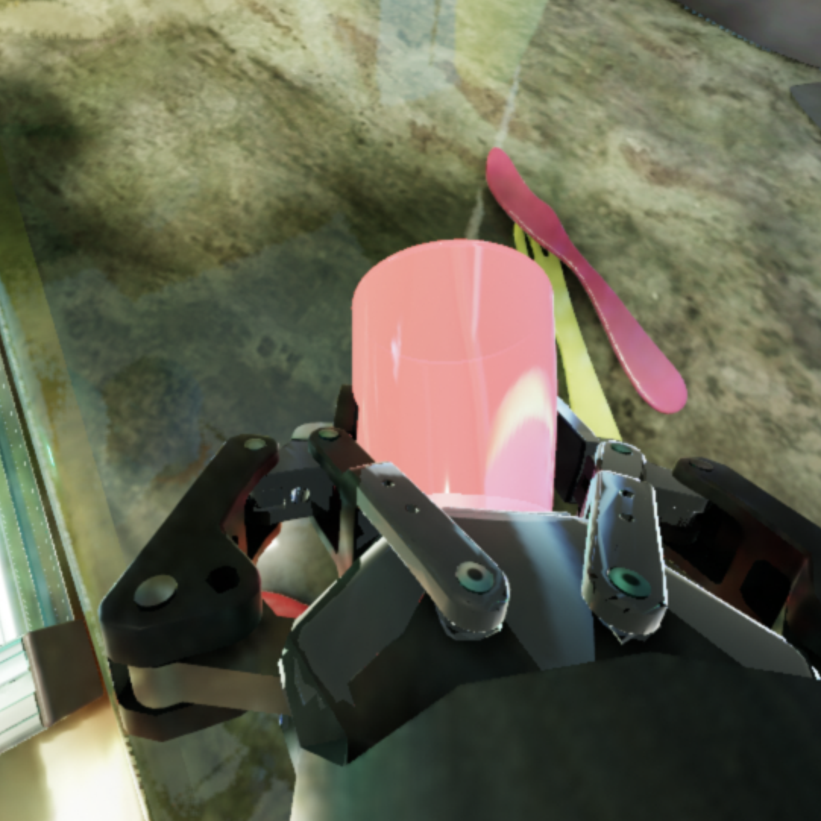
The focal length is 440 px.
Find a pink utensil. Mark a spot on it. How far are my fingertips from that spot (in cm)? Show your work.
Where the fingertips would meet: pixel (442, 410), depth ≈ 17.1 cm
Pink utensil: pixel (657, 378), depth ≈ 21.3 cm
Forward = object depth − fingertip depth = 21.3 − 17.1 = 4.2 cm
Right of the fingertips ≈ 11.0 cm
Down from the fingertips ≈ -1.4 cm
Total distance = √(forward² + right² + down²) = √(4.2² + 11.0² + (-1.4)²) = 11.9 cm
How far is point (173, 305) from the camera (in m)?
0.230
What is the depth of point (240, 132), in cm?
26.8
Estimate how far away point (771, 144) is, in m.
0.268
